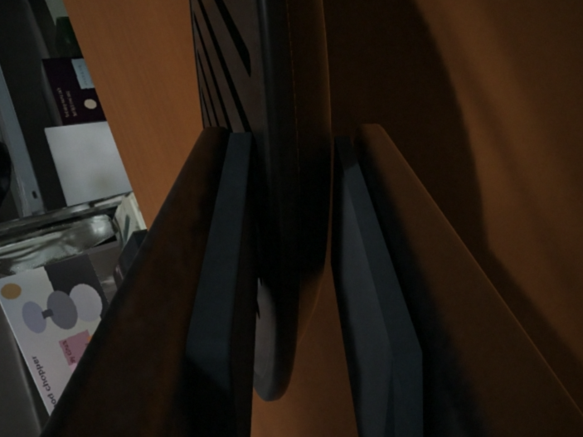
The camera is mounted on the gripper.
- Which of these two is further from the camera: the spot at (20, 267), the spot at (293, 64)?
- The spot at (20, 267) is further.
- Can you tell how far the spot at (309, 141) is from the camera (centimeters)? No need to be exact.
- About 6 cm.
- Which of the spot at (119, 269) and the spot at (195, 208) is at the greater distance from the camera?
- I think the spot at (119, 269).
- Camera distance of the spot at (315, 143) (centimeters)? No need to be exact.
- Maybe 6 cm.
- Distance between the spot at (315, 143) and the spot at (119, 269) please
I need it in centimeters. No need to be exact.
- About 140 cm, straight-line.
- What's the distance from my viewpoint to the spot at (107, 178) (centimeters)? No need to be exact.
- The depth is 138 cm.
